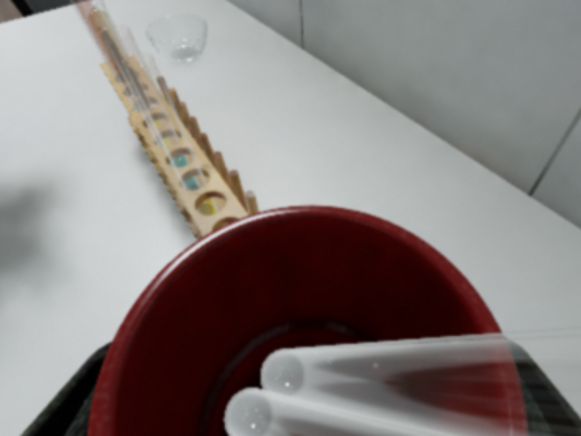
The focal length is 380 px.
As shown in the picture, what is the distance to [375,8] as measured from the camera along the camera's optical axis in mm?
426

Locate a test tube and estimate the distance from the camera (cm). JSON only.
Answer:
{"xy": [164, 110], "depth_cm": 24.6}

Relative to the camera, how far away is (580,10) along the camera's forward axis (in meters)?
0.261

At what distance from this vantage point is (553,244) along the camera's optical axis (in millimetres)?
339

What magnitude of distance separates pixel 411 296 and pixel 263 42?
57.9cm

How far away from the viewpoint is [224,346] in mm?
133

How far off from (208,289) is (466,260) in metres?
0.294

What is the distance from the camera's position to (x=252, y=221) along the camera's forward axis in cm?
10.0

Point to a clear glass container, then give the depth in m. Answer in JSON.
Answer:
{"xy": [181, 28], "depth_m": 0.588}

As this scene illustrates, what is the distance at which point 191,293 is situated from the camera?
10.1 centimetres

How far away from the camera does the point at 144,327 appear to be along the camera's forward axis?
8.7cm

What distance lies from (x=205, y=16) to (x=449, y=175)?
51.4 cm

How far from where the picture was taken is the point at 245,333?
5.52 inches

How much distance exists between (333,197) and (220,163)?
12.0 cm

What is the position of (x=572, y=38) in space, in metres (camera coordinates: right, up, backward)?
(0.225, 0.143, -0.275)

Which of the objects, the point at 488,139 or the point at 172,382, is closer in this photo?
the point at 172,382

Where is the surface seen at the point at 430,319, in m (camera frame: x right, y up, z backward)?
(0.039, -0.027, -0.103)

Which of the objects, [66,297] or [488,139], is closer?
[66,297]
